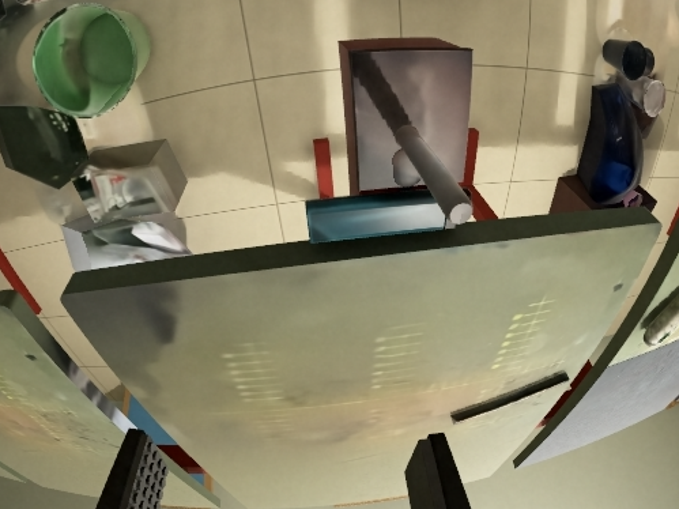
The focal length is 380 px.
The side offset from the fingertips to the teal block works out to 4 cm to the right.
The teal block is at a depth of 17 cm.
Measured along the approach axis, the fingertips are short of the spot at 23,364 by 10 cm.
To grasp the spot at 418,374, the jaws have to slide right.
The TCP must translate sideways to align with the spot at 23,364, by 22 cm to the left.
